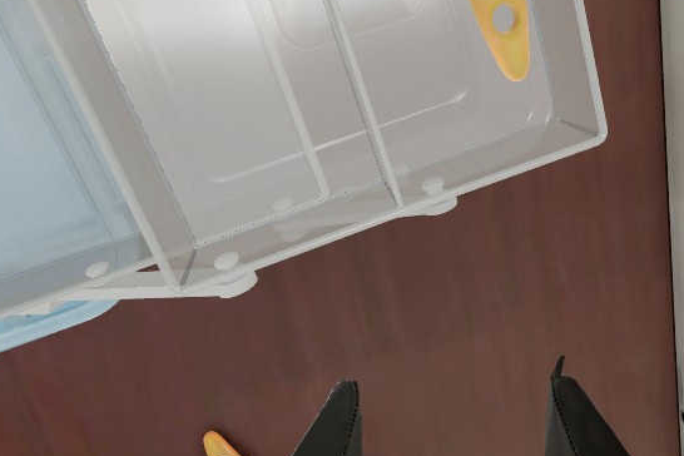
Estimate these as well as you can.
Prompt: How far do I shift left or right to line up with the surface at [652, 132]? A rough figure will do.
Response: Roughly 0.10m to the right for the surface at [652, 132].

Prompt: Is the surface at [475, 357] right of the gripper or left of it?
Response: right

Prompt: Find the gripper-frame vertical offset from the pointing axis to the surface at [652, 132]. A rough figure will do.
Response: In the gripper frame, the vertical correction needed to align with the surface at [652, 132] is 0.04m down.

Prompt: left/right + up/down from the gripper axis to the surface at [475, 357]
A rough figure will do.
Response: The alignment correction needed for the surface at [475, 357] in the gripper's frame is 0.02m to the right and 0.15m down.

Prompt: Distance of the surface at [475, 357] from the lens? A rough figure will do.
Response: Depth: 0.30m.

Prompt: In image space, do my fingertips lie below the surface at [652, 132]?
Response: Yes.

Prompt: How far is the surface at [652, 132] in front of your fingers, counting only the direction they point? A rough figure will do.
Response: 0.20m or so.

